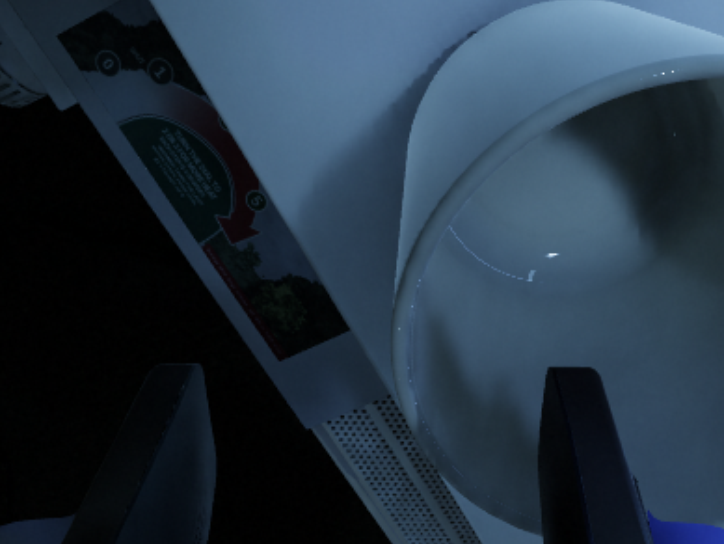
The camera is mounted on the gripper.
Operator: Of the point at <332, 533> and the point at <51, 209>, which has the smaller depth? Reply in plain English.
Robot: The point at <51, 209>.
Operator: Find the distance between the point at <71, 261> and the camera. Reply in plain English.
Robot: About 1023 millimetres from the camera.
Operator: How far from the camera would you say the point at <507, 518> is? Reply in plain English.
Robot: 137 millimetres from the camera.
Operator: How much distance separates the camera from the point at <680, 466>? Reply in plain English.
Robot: About 152 millimetres from the camera.
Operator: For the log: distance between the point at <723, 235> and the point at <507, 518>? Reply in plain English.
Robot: Just about 94 millimetres.
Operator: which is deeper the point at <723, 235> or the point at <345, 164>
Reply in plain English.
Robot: The point at <345, 164>.
